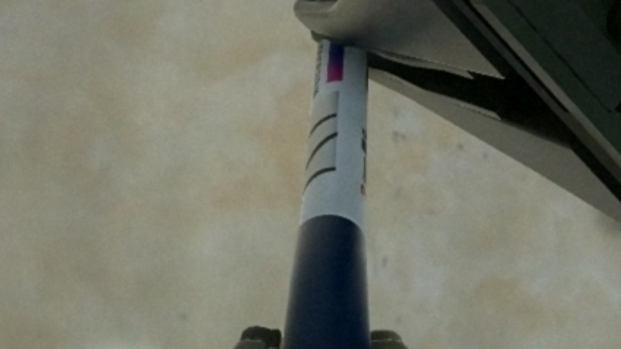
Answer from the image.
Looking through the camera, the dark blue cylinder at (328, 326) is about 13 centimetres away.
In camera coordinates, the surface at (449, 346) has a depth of 32 centimetres.
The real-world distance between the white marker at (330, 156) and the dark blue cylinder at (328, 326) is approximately 4 centimetres.
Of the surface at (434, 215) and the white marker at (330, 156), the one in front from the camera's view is the white marker at (330, 156).
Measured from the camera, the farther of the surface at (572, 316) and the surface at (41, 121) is the surface at (572, 316).
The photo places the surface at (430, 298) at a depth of 32 centimetres.
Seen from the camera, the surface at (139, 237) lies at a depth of 28 centimetres.
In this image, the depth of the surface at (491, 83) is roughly 16 centimetres.
